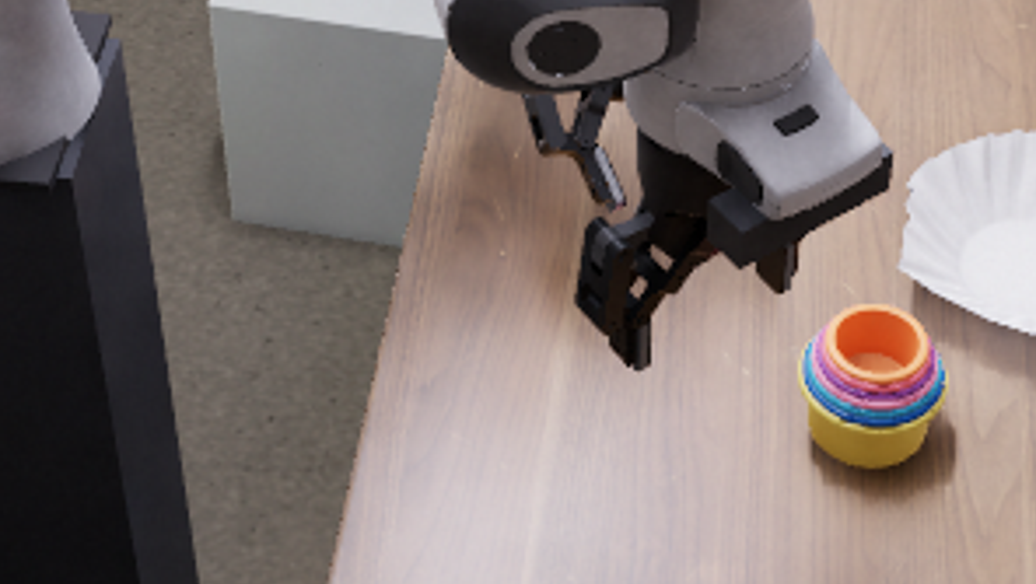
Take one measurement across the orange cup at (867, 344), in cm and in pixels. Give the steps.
True size ≈ 5.8 cm
Endpoints: (826, 344), (926, 344)
Size in pixels = 926 - 826 = 100 px
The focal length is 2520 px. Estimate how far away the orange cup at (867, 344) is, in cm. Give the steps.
Distance = focal length * true size / size in pixels = 2520 * 5.8 / 100 = 146.2 cm
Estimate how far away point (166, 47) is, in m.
3.096
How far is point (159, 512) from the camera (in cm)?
201.2
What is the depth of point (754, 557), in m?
1.432
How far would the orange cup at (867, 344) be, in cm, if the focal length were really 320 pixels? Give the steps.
Distance = focal length * true size / size in pixels = 320 * 5.8 / 100 = 18.6 cm
